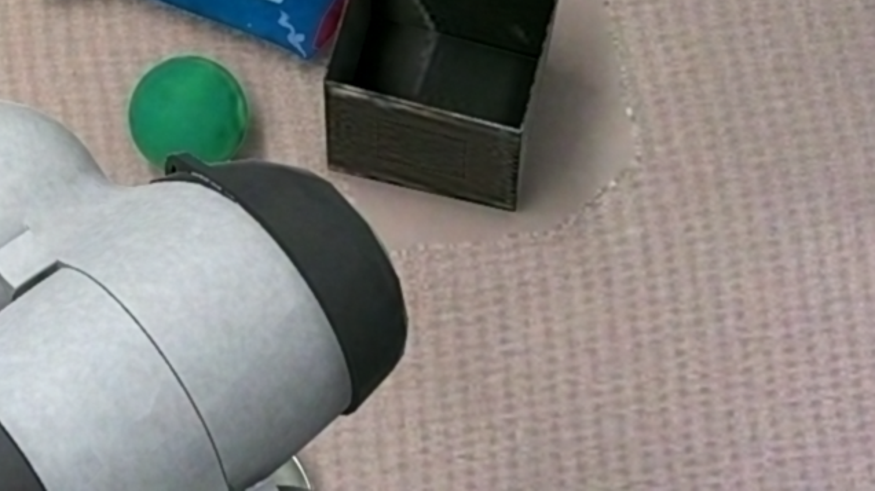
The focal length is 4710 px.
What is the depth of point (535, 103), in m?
2.582
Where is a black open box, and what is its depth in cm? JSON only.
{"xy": [401, 41], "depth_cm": 262.8}
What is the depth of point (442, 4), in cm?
260.4
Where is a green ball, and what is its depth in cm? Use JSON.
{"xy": [172, 124], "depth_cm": 253.6}
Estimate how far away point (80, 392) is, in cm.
173.1
